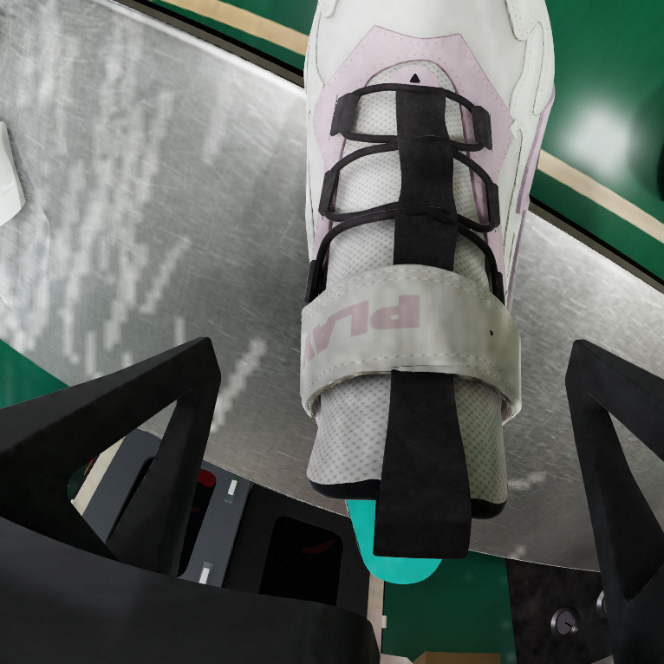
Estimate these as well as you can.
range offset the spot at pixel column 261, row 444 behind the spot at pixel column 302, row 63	129 millimeters
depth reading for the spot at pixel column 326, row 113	135 millimeters
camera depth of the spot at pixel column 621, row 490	84 millimeters
